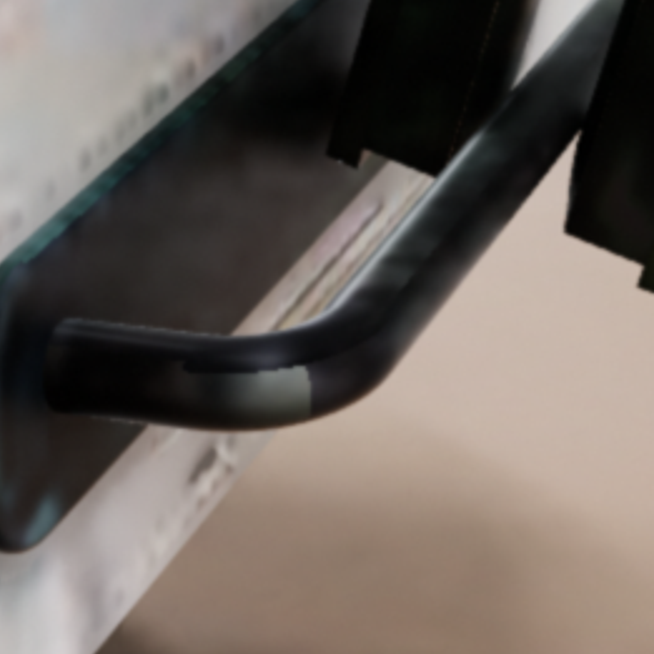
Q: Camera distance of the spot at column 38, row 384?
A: ~307 millimetres
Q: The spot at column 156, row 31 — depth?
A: ~332 millimetres
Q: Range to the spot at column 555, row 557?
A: ~580 millimetres
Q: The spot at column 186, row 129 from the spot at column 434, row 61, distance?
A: ~43 millimetres
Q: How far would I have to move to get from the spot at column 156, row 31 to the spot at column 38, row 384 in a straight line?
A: ~47 millimetres
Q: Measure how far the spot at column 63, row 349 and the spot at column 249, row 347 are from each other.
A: ~20 millimetres
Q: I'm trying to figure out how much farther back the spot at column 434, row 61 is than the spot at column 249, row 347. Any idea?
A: ~63 millimetres
